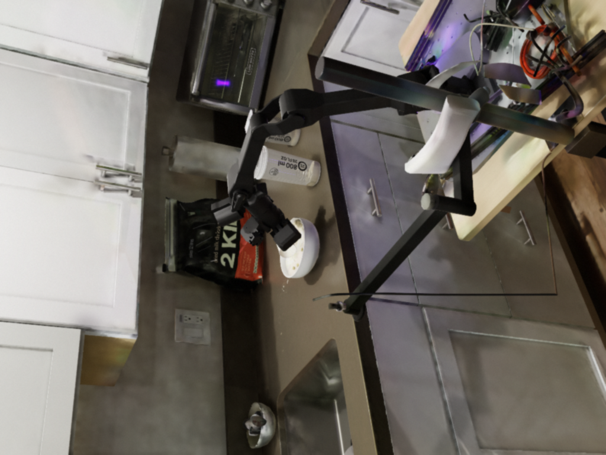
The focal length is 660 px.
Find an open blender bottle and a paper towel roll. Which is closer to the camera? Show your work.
Open blender bottle: pixel (288, 172), depth ≈ 181.3 cm
Paper towel roll: pixel (190, 156), depth ≈ 227.2 cm
Comparison: 181.3 < 227.2
Closer: open blender bottle
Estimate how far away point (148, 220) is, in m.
2.275
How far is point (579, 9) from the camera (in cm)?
120.6
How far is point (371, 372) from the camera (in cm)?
147.2
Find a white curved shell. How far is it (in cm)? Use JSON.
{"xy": [454, 124], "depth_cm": 99.8}
